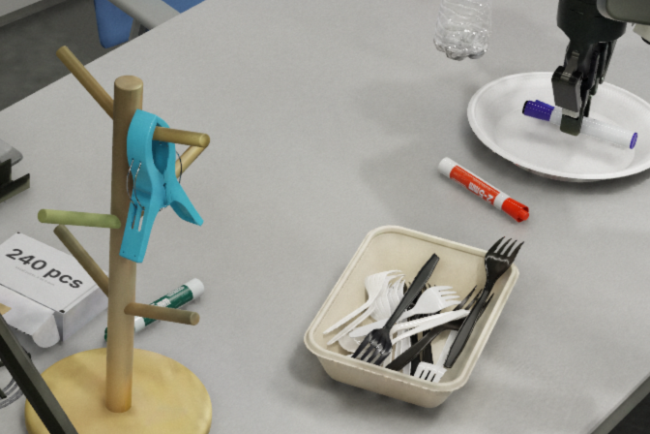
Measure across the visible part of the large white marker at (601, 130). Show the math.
Actual size ≈ 6.1 cm
Edge pixels: (582, 125), (636, 141)
Size in the image = √((636 - 582)² + (141 - 125)²) = 56 px
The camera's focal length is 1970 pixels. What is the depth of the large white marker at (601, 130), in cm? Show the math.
Distance = focal length · actual size / size in the image = 1970 · 6.1 / 56 = 214.6 cm
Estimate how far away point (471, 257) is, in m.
1.918
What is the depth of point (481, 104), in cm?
218.8
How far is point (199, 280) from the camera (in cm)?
189.8
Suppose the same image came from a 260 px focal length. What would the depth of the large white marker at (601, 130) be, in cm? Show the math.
Distance = focal length · actual size / size in the image = 260 · 6.1 / 56 = 28.3 cm
